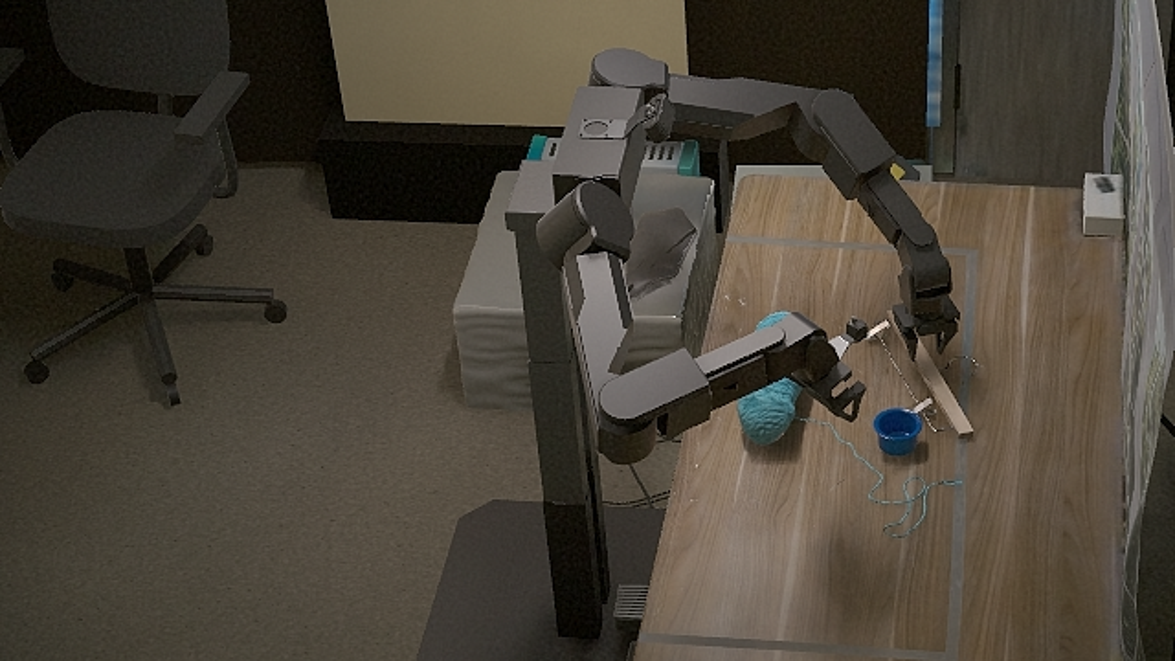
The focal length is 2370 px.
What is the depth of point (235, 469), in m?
5.406
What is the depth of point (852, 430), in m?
4.039
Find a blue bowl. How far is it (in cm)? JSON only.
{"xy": [900, 441], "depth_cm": 395.5}
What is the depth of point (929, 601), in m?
3.710
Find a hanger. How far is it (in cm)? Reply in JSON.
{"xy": [933, 380], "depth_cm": 410.1}
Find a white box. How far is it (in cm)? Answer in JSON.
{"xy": [1096, 215], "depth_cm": 438.6}
